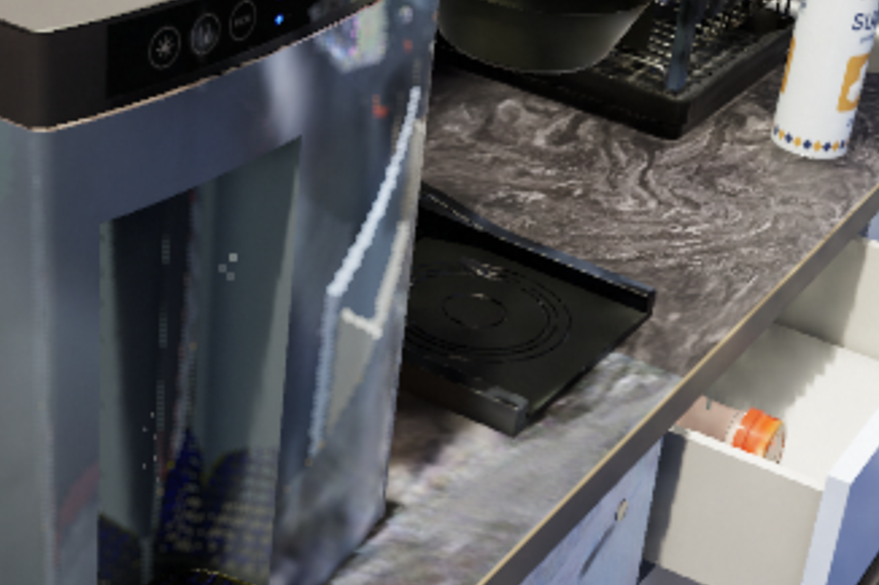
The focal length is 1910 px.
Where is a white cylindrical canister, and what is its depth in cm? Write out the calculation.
Location: (847, 9)
Opposite edges: (790, 45), (867, 64)
Size in the image = √((867 − 790)² + (64 − 45)²) = 79 px
True size ≈ 7.3 cm
Depth = focal length × true size ÷ size in the image = 1910 × 7.3 ÷ 79 = 176.5 cm
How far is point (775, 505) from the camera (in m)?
1.477
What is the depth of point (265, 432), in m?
1.022
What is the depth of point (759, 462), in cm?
147.3
